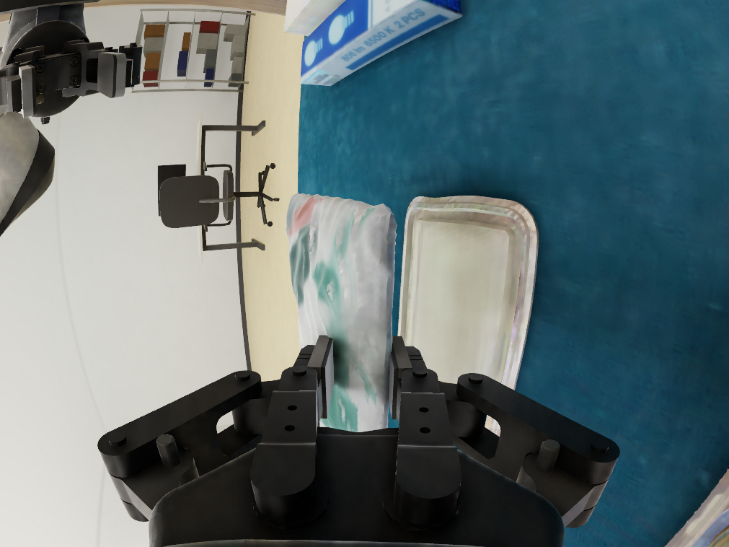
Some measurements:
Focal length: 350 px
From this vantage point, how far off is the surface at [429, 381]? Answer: approx. 0.106 m
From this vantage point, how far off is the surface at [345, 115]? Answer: approx. 0.353 m
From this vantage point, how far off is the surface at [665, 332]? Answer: approx. 0.111 m
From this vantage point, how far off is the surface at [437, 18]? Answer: approx. 0.195 m
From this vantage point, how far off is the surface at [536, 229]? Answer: approx. 0.171 m
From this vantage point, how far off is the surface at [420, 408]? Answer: approx. 0.082 m
